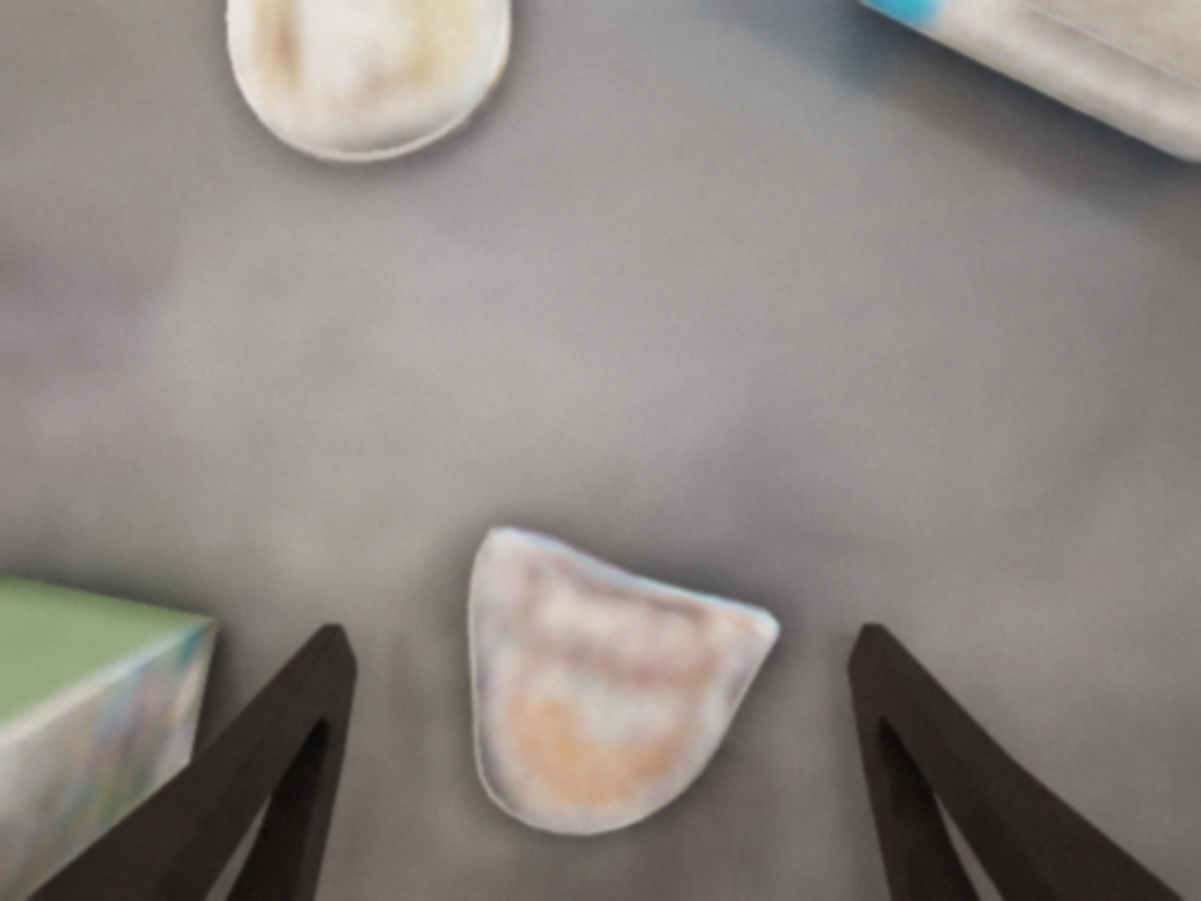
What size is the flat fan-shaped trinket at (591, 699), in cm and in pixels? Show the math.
Real size ≈ 5.9 cm
Edge pixels: (547, 830), (634, 575)
Apparent size = √((634 - 547)² + (830 - 575)²) = 269 px
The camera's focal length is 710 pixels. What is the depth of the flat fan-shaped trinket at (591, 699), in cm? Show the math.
Distance = focal length × real size / apparent size = 710 × 5.9 / 269 = 15.6 cm
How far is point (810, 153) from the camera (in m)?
0.144
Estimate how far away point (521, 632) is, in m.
0.149
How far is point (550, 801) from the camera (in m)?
0.152
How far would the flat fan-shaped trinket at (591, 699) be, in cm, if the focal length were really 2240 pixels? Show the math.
Distance = focal length × real size / apparent size = 2240 × 5.9 / 269 = 49.1 cm
